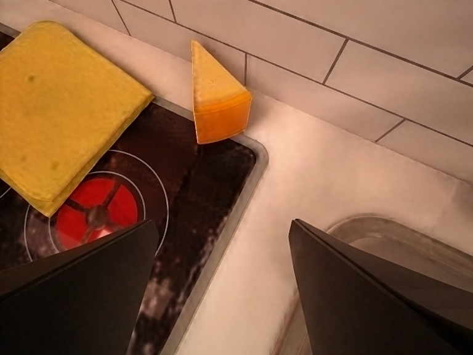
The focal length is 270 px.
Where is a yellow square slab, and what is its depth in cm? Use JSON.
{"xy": [85, 98], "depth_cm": 18.4}
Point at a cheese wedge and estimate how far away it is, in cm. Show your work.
Position in the image: (214, 87)
Edges: (192, 91), (247, 90)
Size in pixels = √((247 − 192)² + (91 − 90)²) = 55 px
Actual size ≈ 3.1 cm
Depth = focal length × actual size ÷ size in pixels = 270 × 3.1 ÷ 55 = 15.2 cm
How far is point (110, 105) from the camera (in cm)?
18.3
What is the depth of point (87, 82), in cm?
18.7
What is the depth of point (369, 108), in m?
0.160
